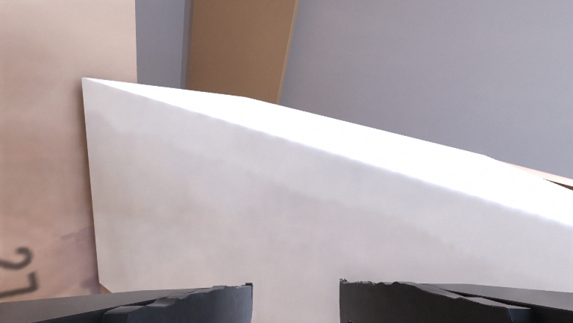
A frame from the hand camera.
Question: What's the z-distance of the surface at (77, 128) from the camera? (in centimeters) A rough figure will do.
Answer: 19

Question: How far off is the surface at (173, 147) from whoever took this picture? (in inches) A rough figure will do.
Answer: 5

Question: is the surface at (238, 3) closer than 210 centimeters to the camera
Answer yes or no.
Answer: yes

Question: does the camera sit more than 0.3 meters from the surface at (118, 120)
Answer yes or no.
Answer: no

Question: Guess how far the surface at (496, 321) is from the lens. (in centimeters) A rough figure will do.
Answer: 2

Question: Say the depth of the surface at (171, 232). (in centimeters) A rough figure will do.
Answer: 16

